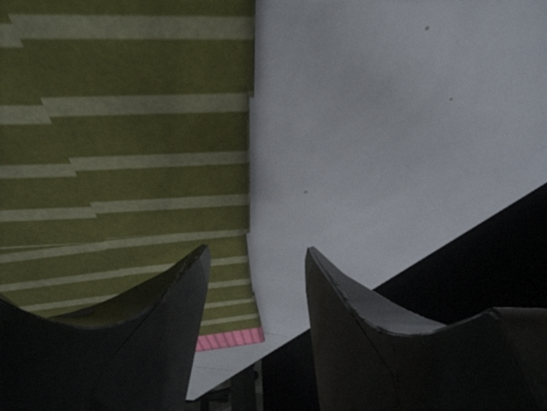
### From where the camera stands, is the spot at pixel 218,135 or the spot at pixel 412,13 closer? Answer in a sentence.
The nearer one is the spot at pixel 412,13.

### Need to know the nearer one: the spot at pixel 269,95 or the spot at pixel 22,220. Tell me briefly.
Looks like the spot at pixel 269,95.

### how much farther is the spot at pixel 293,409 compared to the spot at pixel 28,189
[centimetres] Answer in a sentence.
I'd say 119.2 cm.

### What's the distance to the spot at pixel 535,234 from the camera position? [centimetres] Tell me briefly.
About 89.2 cm from the camera.

